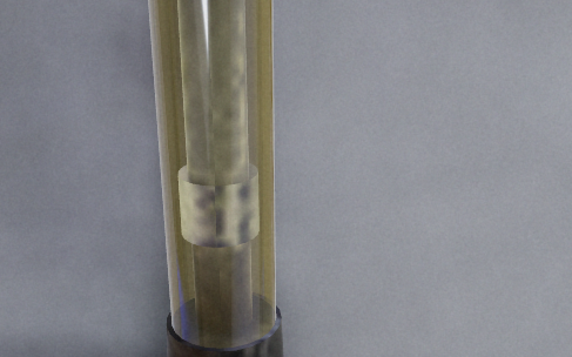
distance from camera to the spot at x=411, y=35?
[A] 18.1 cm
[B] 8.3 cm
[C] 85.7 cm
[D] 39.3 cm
B
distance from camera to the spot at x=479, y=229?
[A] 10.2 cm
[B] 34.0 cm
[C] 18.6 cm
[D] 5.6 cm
A
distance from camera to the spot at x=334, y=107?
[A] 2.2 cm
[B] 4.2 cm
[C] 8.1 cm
C
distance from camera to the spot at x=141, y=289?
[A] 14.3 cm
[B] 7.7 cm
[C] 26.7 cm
B
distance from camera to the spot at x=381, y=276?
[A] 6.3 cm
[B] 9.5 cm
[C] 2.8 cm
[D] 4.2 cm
B
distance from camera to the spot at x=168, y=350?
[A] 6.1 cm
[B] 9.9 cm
A
